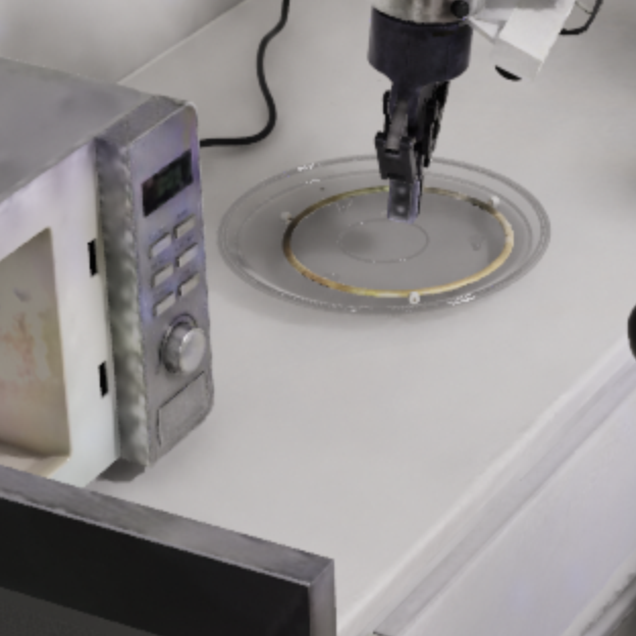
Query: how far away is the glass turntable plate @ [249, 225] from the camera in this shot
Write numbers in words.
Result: seven feet
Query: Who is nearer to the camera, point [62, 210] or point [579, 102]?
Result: point [62, 210]
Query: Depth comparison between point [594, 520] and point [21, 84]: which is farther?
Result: point [594, 520]
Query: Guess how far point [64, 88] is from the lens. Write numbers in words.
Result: six feet
